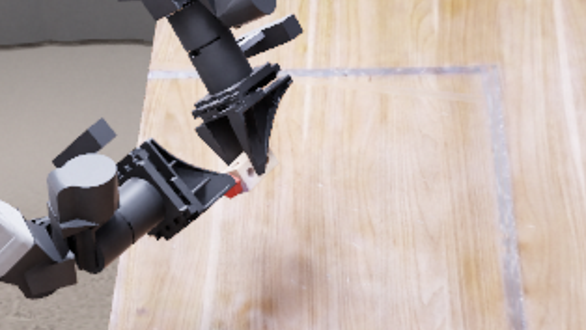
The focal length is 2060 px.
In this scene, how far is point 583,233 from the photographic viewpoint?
8.173 ft

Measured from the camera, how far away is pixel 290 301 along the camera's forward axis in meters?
2.419

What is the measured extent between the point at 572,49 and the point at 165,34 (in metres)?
0.564

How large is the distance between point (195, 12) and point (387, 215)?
15.98 inches

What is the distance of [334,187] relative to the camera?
2.586 meters

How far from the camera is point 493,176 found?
2.589 metres

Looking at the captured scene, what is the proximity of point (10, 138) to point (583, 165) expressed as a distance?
72.58 inches

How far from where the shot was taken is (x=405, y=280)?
2438 millimetres

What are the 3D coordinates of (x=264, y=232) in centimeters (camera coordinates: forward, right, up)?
(252.3, -3.5, -8.2)

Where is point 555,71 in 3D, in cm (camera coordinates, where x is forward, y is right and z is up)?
(276.3, 35.1, 12.5)

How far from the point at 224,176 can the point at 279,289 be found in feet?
0.706

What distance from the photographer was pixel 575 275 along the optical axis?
243.2 cm

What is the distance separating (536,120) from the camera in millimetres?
2679

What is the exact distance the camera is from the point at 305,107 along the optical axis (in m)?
2.726

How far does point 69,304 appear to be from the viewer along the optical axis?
12.352 feet

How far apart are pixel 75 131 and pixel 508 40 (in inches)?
61.22

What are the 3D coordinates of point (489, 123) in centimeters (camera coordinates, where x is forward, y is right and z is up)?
(267.7, 25.5, 5.3)

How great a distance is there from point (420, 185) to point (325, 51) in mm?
328
